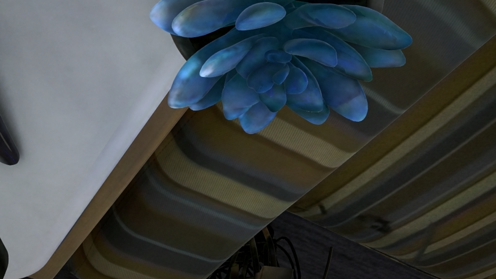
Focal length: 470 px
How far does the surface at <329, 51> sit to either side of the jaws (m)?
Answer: 0.018 right
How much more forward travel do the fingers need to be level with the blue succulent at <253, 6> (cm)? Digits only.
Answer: 3.3
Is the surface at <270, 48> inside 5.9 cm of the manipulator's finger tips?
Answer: Yes
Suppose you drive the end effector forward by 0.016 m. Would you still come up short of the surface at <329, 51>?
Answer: Yes
